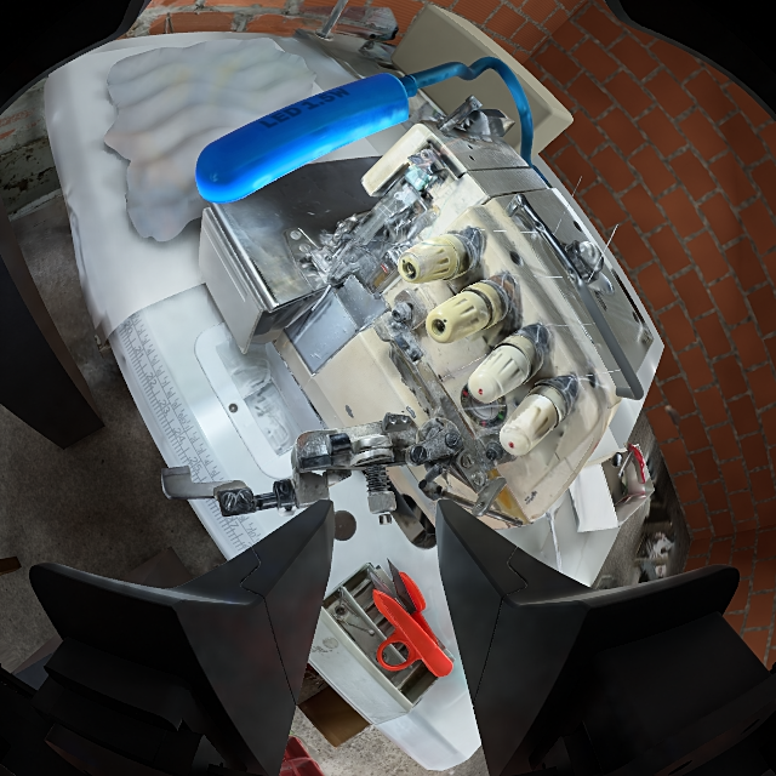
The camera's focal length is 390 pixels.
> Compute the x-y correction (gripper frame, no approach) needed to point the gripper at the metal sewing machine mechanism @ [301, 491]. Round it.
4 cm to the left, 3 cm down
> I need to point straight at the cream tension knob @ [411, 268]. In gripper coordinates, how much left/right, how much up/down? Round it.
1 cm to the right, 7 cm up
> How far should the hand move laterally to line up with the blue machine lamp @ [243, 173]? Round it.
4 cm to the left
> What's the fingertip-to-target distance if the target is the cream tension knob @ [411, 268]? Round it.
10 cm
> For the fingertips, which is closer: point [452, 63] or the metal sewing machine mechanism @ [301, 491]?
the metal sewing machine mechanism @ [301, 491]
